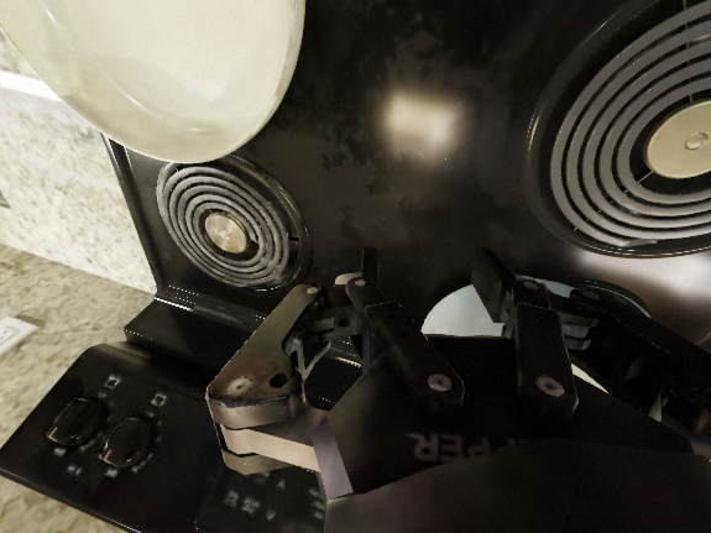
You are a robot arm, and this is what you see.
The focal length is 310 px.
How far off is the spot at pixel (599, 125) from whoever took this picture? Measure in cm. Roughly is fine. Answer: 24
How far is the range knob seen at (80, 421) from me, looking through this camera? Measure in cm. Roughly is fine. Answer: 38
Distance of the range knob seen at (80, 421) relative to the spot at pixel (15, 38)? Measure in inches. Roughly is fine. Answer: 16
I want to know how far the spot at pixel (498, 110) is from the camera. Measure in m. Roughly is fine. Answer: 0.26
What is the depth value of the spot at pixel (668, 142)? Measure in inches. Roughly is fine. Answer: 9
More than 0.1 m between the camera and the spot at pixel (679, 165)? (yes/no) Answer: Yes.
